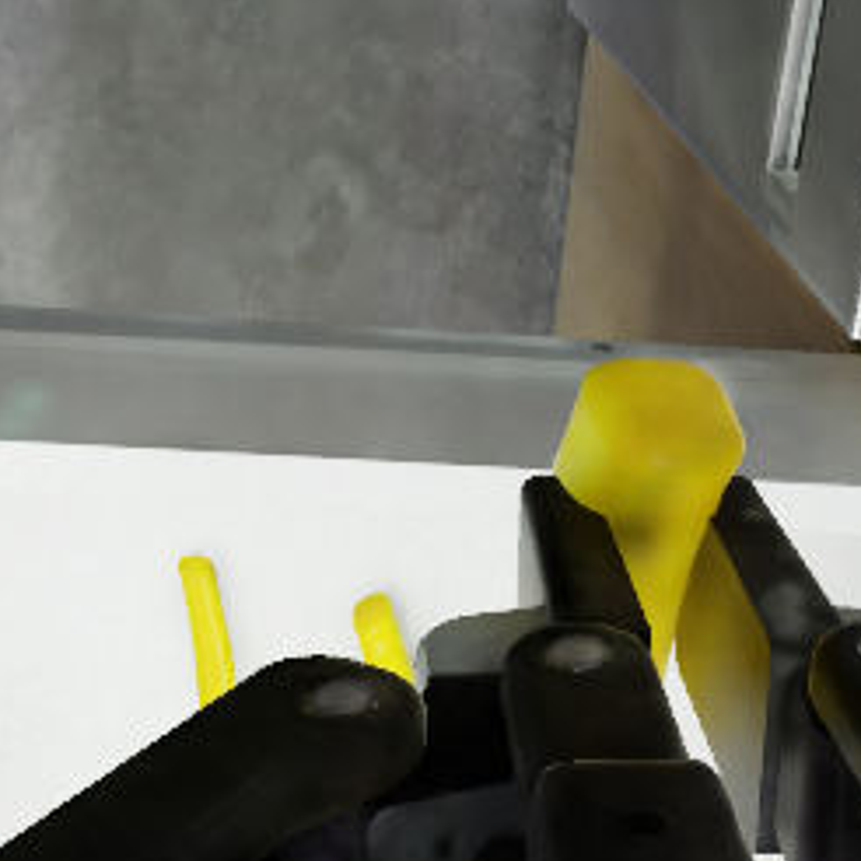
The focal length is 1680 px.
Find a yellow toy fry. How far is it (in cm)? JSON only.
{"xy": [649, 488], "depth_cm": 15.4}
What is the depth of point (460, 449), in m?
0.42
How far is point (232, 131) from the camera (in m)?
1.18
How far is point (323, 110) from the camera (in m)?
1.18
